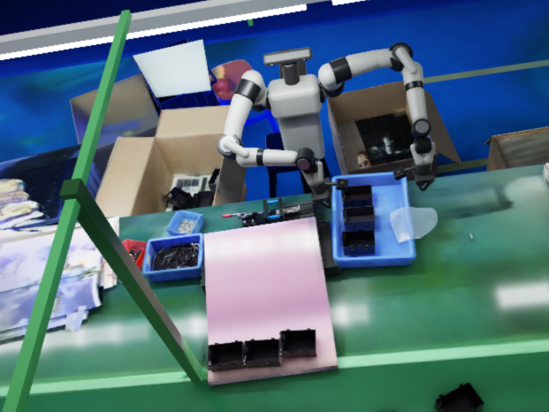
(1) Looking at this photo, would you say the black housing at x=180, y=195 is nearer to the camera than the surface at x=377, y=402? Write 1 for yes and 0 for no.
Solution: 0
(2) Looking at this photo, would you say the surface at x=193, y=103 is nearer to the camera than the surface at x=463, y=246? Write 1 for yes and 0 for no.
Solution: 0
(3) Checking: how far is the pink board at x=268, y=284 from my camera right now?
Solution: Looks like 2.07 metres.
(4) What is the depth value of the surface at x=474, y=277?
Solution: The surface at x=474, y=277 sits about 2.03 metres away.
